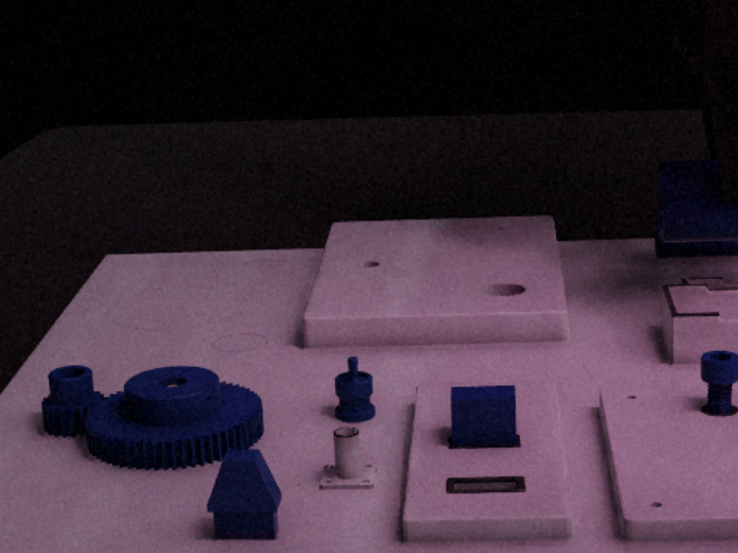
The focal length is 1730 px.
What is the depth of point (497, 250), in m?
0.769
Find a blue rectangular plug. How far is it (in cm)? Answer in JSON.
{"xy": [475, 413], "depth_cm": 56.1}
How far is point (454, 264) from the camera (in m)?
0.750
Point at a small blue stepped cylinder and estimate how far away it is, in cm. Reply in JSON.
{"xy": [353, 397], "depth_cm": 61.1}
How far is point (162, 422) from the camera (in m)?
0.589
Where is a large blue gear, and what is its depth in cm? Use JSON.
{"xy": [161, 433], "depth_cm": 58.4}
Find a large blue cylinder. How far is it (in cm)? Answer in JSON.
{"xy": [688, 185], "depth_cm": 70.6}
